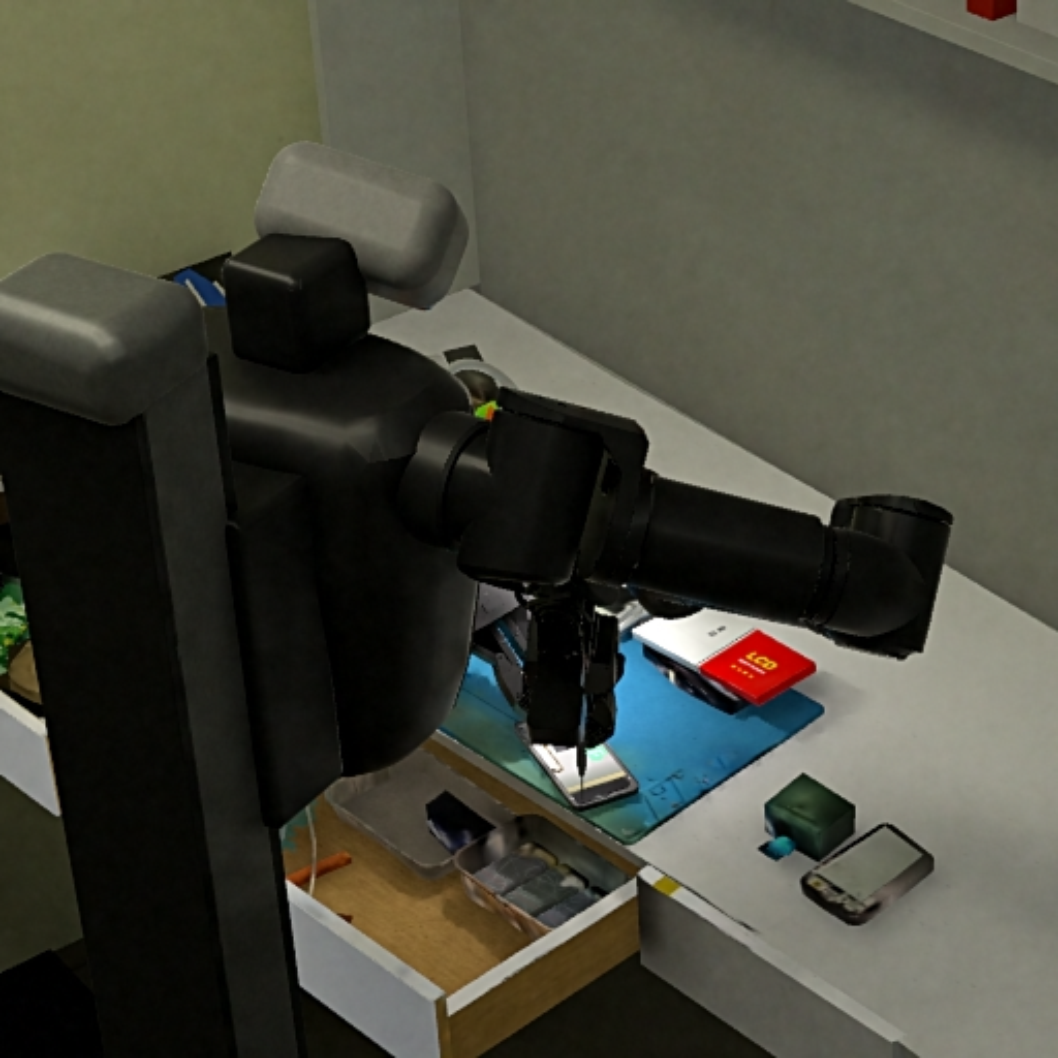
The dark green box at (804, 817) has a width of 0.08 meters.
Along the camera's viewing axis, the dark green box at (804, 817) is 2.62 meters out.
